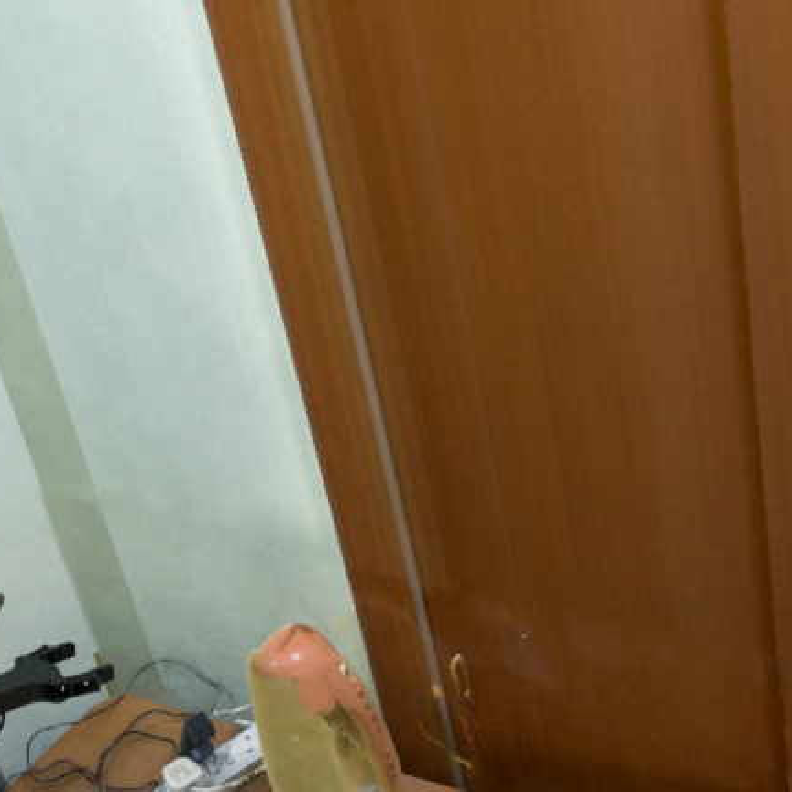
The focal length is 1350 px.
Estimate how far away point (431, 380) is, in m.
1.33
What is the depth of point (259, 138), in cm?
129.7
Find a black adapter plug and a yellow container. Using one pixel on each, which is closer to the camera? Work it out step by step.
Black adapter plug: at (198, 750), depth: about 160.7 cm
Yellow container: at (327, 725), depth: about 144.3 cm
Compare the depths: 144.3 < 160.7
Closer to the camera: yellow container
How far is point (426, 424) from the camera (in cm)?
136.7
